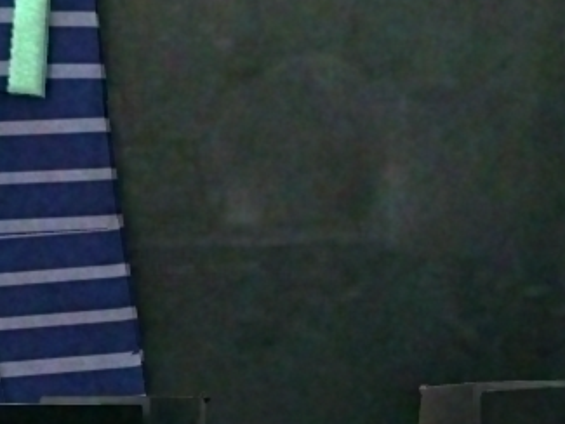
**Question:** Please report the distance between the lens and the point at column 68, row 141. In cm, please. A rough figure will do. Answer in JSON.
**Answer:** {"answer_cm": 39}

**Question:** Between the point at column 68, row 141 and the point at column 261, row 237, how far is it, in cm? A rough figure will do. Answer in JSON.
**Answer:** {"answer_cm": 11}

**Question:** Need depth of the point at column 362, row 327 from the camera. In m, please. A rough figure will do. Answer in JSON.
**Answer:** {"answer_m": 0.40}

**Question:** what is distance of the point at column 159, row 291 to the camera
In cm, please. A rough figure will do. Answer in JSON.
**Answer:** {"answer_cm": 40}

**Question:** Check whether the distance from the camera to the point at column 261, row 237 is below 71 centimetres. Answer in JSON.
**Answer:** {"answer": true}

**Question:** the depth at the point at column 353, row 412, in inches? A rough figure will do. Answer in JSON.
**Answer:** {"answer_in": 16}

